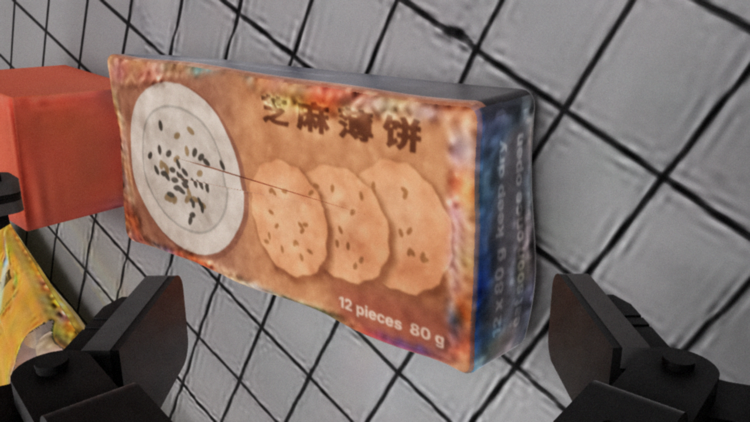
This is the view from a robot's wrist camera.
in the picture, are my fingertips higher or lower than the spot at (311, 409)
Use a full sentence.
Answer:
In the picture, the fingertips appear higher than the spot at (311, 409).
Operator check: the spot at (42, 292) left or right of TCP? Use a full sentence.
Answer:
Compared with the jaws, the spot at (42, 292) is off to the left.
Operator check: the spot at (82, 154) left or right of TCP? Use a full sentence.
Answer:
Compared with the jaws, the spot at (82, 154) is off to the left.
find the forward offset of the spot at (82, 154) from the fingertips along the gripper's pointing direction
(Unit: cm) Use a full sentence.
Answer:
The forward distance from the fingertips along the gripper's axis to the spot at (82, 154) is 19.2 cm.
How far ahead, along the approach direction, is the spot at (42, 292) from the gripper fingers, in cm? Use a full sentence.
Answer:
Along where the gripper points, the separation between its tips and the spot at (42, 292) is 26.9 cm.
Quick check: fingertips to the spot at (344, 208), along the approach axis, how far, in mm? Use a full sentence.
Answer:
The approach depth from the fingertips to the spot at (344, 208) is about 78 mm.
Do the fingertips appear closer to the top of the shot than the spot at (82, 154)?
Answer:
No.
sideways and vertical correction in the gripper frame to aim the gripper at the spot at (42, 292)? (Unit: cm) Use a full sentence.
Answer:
Move the gripper 22.9 cm to the left and 11.7 cm down.
